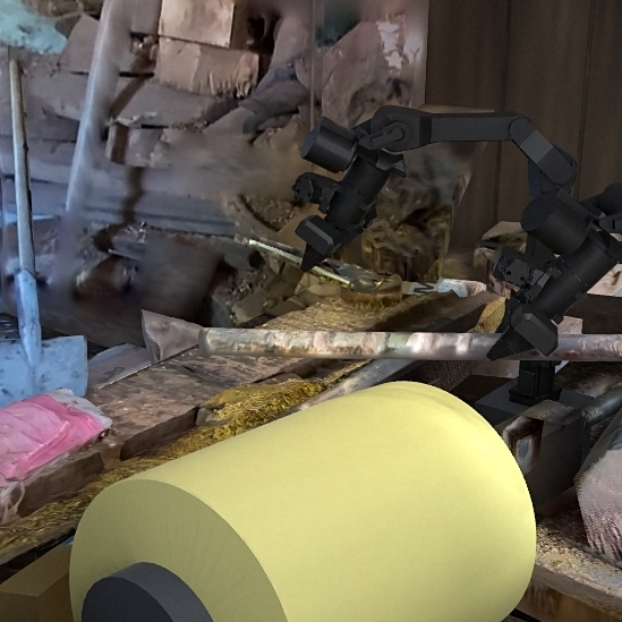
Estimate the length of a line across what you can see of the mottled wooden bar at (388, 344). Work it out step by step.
Real size ~ 38.2 cm
Opposite edges: (198, 341), (491, 347)
Apparent size = sqrt((491 - 198)**2 + (347 - 341)**2) = 293 px
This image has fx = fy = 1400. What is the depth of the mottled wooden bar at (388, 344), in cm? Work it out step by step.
Depth = focal length * real size / apparent size = 1400 * 38.2 / 293 = 182.5 cm
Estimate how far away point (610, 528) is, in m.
1.742
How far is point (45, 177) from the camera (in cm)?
325.5
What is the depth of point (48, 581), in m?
1.655
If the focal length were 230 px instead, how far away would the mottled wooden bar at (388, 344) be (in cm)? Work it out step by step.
Depth = focal length * real size / apparent size = 230 * 38.2 / 293 = 30.0 cm
